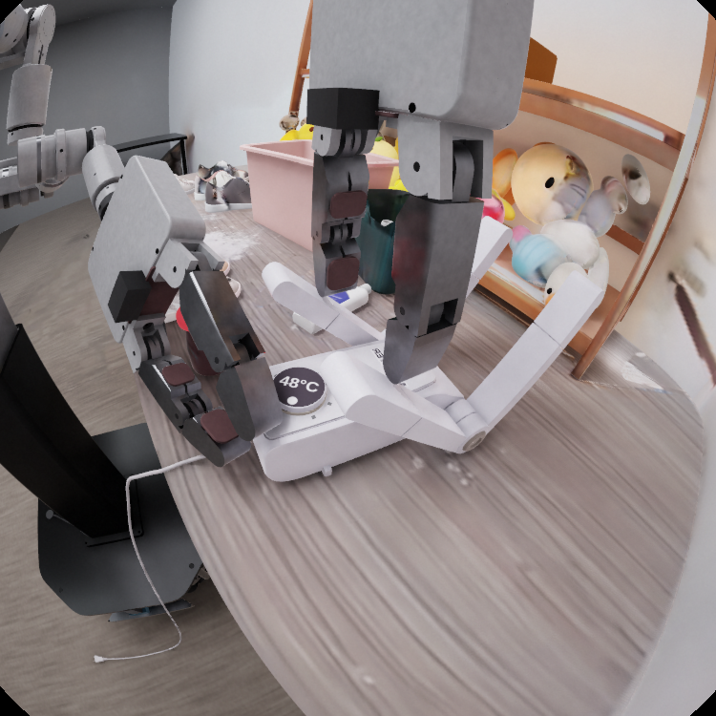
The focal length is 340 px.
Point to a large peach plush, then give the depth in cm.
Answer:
[537,173], 49.7 cm

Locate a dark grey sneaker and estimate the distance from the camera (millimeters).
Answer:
(241, 188), 782 millimeters

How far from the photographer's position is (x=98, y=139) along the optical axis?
27.8cm

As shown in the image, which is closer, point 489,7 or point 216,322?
point 489,7

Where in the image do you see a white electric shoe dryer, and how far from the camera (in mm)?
(334, 385), 188 mm

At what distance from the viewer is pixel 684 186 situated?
1.244ft

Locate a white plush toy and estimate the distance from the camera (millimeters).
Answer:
[579,244], 461 millimeters

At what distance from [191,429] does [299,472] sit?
0.101 metres

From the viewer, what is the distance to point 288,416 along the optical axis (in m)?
0.264

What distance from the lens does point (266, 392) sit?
23.7cm

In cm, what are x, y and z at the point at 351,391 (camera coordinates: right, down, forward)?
(-0.3, 1.8, 18.0)

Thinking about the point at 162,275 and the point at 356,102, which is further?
the point at 162,275

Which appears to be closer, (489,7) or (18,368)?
(489,7)

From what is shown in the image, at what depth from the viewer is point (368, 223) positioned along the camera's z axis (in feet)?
1.708

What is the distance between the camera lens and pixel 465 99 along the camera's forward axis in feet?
0.322

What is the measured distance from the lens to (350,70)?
0.466ft

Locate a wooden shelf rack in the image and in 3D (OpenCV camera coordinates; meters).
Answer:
(646,132), at (0.377, -0.294, 0.251)

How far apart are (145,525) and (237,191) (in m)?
0.881

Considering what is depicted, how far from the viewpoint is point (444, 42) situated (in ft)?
0.288

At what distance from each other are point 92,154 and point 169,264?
254 mm

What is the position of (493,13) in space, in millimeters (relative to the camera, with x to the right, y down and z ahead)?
(51, -131, 72)

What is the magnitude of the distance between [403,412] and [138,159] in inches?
12.57
